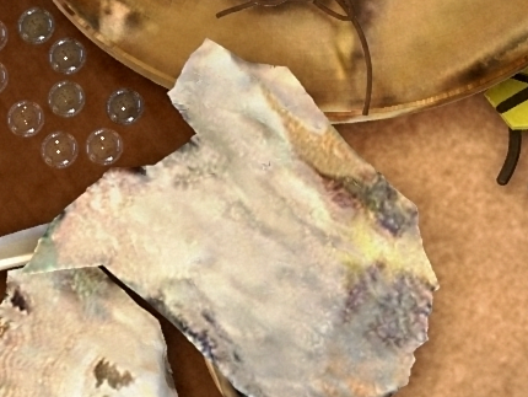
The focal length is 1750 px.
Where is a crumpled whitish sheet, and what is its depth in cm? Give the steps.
Location: (322, 271)
Endpoints: (201, 351), (327, 118)
Size in the image = √((327 - 201)² + (351 - 118)²) = 265 px
True size ≈ 10.8 cm
Distance = focal length · true size / size in the image = 1750 · 10.8 / 265 = 71.3 cm
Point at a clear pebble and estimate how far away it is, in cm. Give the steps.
Location: (102, 140)
Endpoints: (84, 146), (123, 146)
Size in the image = 123 - 84 = 39 px
True size ≈ 1.7 cm
Distance = focal length · true size / size in the image = 1750 · 1.7 / 39 = 76.3 cm
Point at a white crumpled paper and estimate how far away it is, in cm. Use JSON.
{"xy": [80, 381], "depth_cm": 72.0}
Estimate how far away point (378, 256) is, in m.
0.704
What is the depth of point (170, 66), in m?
0.757
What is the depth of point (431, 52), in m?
0.724
